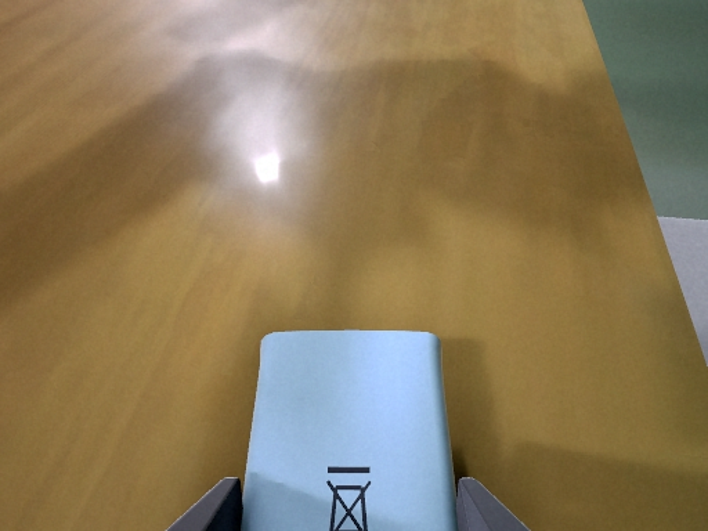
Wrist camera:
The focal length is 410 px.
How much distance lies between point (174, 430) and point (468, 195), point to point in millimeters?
134
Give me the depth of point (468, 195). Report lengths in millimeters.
170
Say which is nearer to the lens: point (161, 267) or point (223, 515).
point (223, 515)
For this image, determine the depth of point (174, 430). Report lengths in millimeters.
112
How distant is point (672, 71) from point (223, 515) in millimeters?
1521
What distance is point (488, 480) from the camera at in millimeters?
105
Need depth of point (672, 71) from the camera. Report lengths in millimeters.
1140
